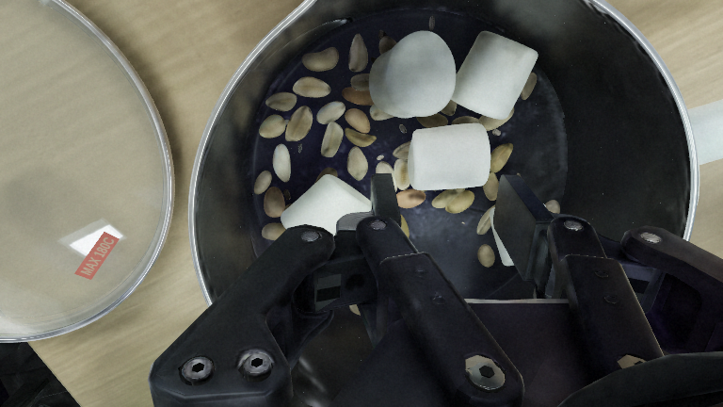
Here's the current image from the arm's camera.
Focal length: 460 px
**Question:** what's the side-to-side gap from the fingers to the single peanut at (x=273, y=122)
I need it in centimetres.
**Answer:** left: 6.9cm

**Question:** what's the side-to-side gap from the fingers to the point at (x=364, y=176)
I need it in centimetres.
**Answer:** left: 2.8cm

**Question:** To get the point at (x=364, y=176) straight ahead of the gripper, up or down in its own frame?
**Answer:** down

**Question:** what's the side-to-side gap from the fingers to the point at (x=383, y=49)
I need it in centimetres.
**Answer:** left: 2.0cm

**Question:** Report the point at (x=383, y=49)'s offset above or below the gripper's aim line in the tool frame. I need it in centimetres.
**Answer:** up: 4.5cm

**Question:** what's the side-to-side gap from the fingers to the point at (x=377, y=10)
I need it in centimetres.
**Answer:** left: 2.2cm

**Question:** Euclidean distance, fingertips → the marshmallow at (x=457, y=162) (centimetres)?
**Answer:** 2.1cm

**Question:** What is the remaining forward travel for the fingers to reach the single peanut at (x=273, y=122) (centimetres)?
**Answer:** 4.3cm

